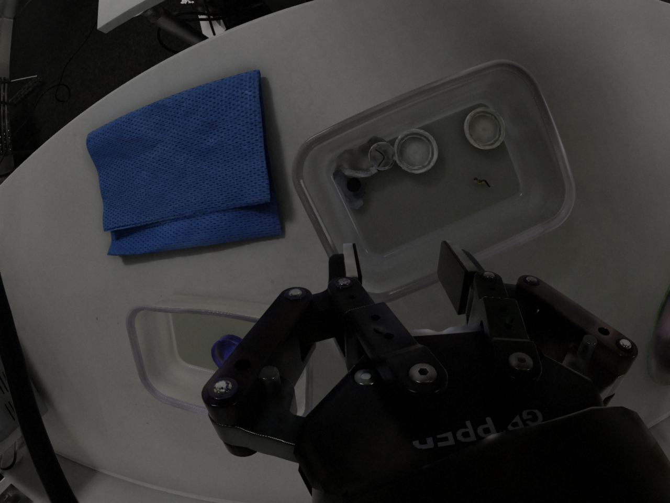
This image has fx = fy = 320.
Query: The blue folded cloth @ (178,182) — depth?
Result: roughly 250 millimetres
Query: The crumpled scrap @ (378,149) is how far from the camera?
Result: roughly 219 millimetres
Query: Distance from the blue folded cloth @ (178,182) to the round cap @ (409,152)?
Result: roughly 193 millimetres
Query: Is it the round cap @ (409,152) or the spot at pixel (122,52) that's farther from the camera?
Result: the spot at pixel (122,52)
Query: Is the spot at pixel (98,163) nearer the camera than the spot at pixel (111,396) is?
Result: yes
